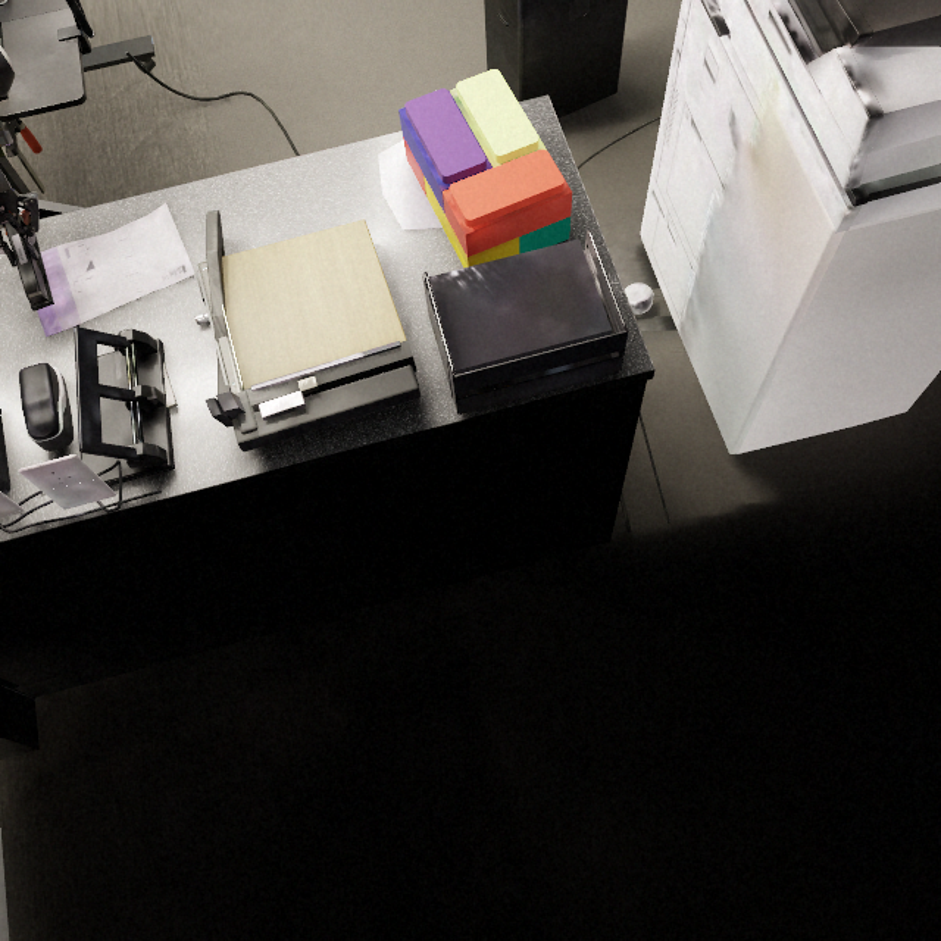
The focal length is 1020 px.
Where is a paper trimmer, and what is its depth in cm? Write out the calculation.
Pixel: (290, 363)
Opposite edges: (213, 335), (386, 282)
Span in pixels = sqrt((386 - 213)^2 + (335 - 282)^2) = 181 px
Physical span: about 30.0 cm
Depth = focal length * physical span / span in pixels = 1020 * 30.0 / 181 = 169.1 cm
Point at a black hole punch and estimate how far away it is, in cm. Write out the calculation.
Pixel: (131, 406)
Opposite edges: (123, 329), (130, 480)
Span in pixels = sqrt((130 - 123)^2 + (480 - 329)^2) = 151 px
Physical span: about 25.3 cm
Depth = focal length * physical span / span in pixels = 1020 * 25.3 / 151 = 170.9 cm
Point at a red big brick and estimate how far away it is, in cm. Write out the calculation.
Pixel: (538, 185)
Opposite edges: (450, 224), (564, 178)
Span in pixels = sqrt((564 - 450)^2 + (224 - 178)^2) = 123 px
Physical span: about 20.2 cm
Depth = focal length * physical span / span in pixels = 1020 * 20.2 / 123 = 167.5 cm
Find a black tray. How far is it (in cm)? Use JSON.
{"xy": [477, 393], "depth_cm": 167.1}
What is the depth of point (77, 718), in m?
2.366
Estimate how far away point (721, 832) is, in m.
2.196
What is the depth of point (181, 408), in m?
1.692
